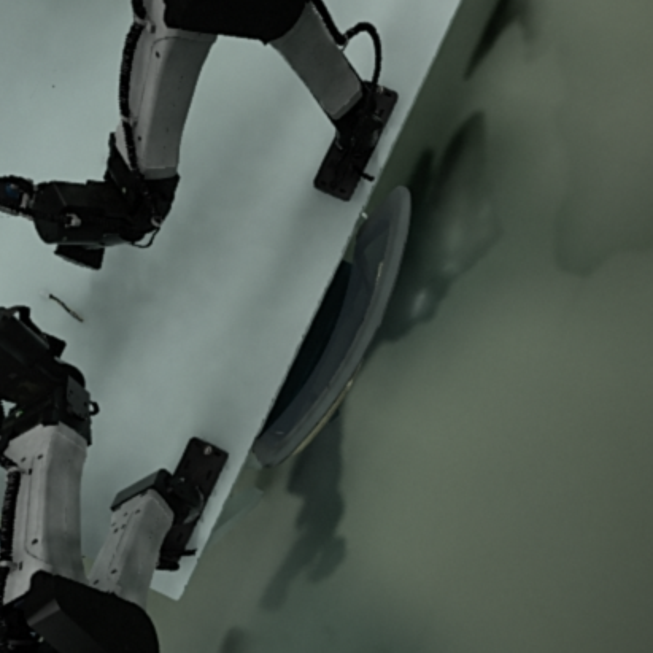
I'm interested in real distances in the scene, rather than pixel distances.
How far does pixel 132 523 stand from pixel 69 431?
131 mm

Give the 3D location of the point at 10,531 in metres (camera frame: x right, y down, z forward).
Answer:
(-0.253, 0.164, 0.329)

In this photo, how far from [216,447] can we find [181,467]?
0.217ft

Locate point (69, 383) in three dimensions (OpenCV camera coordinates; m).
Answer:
(-0.288, 0.066, 0.489)

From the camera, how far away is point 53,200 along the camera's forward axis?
0.531 m

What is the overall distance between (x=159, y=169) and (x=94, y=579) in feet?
1.476

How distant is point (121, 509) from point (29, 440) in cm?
16.5

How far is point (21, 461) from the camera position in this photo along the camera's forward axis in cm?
40.3

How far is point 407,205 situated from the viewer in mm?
623

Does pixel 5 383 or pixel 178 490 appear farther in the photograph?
pixel 178 490

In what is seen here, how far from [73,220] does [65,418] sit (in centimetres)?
22.7

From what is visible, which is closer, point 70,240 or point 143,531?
point 143,531

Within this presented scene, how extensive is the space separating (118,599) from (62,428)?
0.183 metres

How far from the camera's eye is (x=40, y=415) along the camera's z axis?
1.475ft

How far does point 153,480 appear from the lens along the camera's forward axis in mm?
559

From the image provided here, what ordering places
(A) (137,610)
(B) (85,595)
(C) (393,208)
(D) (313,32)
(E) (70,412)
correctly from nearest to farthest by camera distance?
(B) (85,595) < (A) (137,610) < (E) (70,412) < (D) (313,32) < (C) (393,208)

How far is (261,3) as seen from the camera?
44.0 centimetres

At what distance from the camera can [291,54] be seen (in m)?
0.535

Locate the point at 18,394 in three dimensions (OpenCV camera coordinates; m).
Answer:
(-0.342, 0.078, 0.481)

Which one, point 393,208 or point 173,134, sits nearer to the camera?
point 173,134

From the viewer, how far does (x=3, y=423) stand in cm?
45.4

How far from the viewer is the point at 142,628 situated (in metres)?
0.348

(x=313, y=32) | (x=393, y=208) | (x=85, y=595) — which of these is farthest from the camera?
(x=393, y=208)
